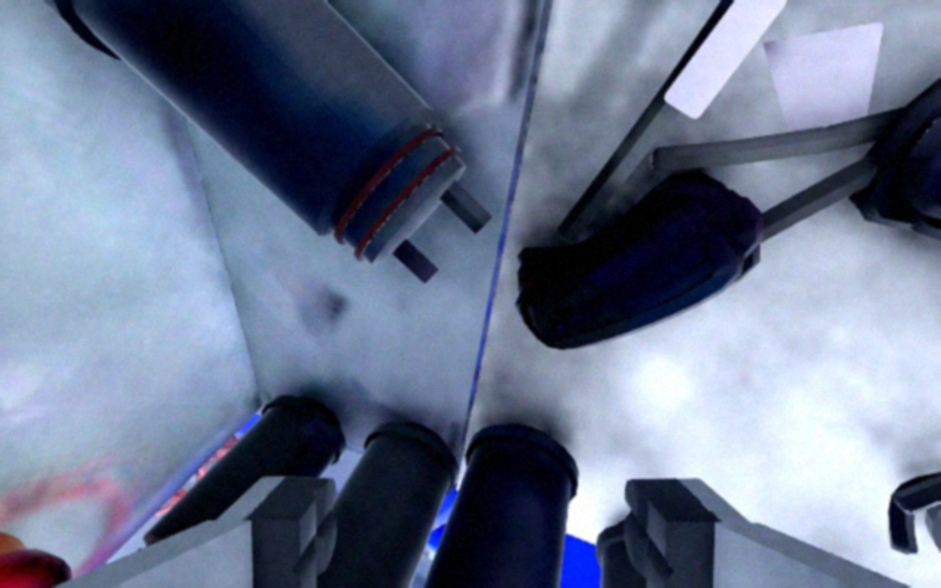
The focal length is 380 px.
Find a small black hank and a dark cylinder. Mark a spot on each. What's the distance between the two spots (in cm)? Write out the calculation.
Small black hank: pixel (650, 265), depth ≈ 8.2 cm
Dark cylinder: pixel (356, 118), depth ≈ 7.3 cm
Gap in the image plane ≈ 6.7 cm
Depth gap = 8.2 - 7.3 = 0.9 cm
Straight-line distance = √(gap in the image plane² + depth gap²) = √(6.7² + 0.9²) = 6.8 cm
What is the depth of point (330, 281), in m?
0.147
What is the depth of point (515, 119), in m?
0.098
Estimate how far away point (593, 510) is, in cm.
17.0
